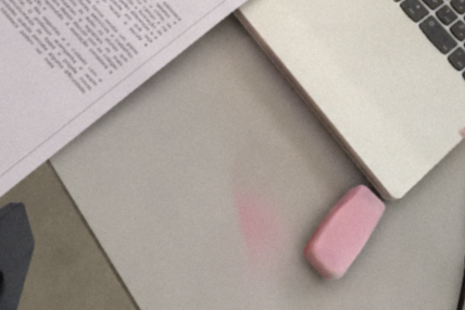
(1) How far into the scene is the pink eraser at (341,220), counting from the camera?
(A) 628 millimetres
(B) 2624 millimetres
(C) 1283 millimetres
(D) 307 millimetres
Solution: (D)
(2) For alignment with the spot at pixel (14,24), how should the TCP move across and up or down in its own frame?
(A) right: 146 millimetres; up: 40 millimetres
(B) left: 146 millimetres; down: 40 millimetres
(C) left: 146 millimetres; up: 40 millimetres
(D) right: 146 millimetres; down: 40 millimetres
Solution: (B)
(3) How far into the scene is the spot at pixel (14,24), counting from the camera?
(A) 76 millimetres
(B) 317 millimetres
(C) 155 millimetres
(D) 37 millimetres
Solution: (B)
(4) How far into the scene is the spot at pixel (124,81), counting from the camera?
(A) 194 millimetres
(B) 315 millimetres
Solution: (B)
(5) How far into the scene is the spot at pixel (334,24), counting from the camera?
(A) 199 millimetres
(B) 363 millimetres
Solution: (B)
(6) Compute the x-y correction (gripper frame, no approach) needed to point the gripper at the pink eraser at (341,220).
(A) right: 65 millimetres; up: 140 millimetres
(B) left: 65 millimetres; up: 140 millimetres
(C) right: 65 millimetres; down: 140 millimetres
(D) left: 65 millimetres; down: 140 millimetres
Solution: (C)
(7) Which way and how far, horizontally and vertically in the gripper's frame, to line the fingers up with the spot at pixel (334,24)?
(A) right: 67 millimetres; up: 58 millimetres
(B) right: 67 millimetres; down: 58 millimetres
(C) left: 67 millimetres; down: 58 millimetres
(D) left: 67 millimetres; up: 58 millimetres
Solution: (B)
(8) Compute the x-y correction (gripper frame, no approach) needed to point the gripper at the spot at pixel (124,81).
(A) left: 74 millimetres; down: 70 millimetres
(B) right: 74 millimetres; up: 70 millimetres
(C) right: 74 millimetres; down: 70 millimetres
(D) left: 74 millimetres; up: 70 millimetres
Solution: (A)
